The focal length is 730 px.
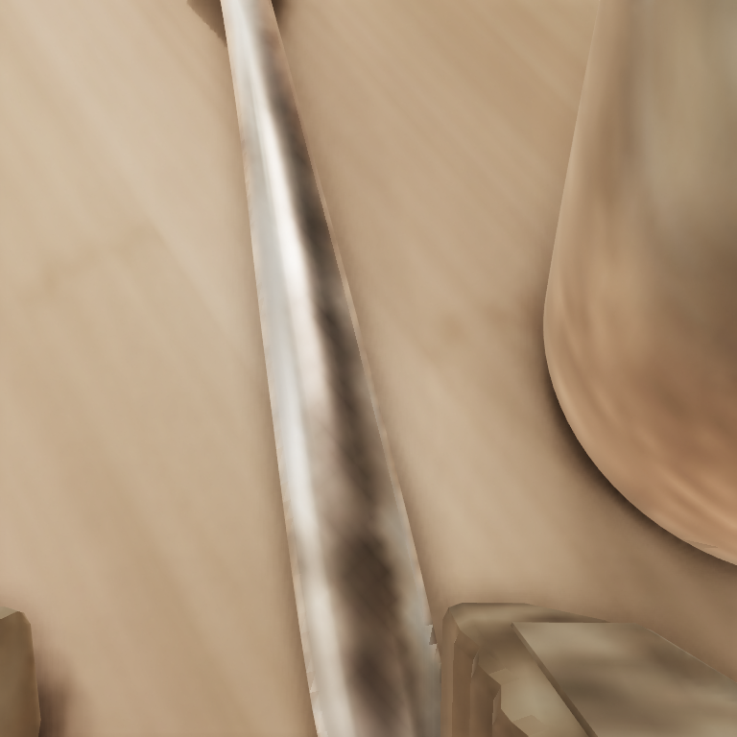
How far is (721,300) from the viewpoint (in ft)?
0.130

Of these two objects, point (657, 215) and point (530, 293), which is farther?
point (530, 293)

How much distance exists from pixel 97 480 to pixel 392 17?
0.252 ft

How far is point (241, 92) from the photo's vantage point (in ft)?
0.280

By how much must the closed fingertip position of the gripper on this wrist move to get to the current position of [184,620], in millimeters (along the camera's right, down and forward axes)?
(-8, -1, 8)

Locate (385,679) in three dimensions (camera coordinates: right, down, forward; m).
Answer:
(0.002, 0.029, 0.068)

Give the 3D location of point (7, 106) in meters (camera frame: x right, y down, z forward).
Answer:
(-0.050, -0.036, 0.102)

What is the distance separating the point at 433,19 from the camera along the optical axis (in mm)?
108

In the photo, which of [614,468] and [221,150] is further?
[221,150]

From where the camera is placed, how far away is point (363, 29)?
4.21 inches

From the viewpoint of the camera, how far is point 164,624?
3.00 inches

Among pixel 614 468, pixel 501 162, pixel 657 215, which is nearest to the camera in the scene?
pixel 657 215

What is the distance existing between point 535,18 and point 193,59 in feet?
0.165

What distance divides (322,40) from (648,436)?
0.250 ft

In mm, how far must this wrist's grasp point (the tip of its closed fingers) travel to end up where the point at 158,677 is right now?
12

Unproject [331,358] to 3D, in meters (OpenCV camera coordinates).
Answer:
(-0.004, -0.001, 0.075)

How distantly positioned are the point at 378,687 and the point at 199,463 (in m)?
0.031

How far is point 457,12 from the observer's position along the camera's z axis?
0.108 m

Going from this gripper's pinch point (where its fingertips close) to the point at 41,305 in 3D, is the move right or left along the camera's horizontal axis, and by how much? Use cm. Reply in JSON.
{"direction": "left", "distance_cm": 2.9}

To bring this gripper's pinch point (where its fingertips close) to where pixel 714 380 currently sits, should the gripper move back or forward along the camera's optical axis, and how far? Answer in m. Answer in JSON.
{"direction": "back", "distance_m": 0.023}

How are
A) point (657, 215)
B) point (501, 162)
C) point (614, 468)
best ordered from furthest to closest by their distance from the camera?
point (501, 162) → point (614, 468) → point (657, 215)

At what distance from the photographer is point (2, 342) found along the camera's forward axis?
8.8 cm

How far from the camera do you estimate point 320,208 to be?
8.1 centimetres

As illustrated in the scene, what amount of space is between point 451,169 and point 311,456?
0.046 m

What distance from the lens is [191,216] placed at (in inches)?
3.74

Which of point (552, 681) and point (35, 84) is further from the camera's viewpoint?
point (35, 84)

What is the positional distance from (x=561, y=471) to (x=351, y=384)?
2.6 centimetres
